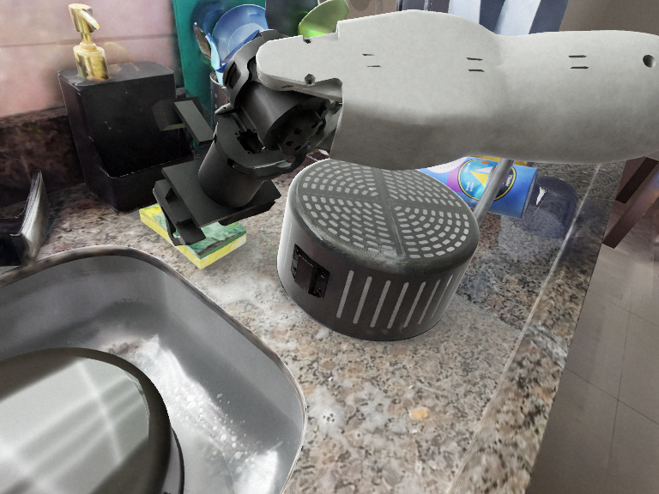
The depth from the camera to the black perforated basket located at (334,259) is 34 cm.
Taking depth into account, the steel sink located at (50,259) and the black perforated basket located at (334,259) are 30 cm apart.
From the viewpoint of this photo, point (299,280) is 37 cm away.
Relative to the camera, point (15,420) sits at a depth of 32 cm.
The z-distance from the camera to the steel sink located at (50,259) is 40 cm.
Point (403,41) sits 27 cm from the camera.
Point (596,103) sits 28 cm from the camera.
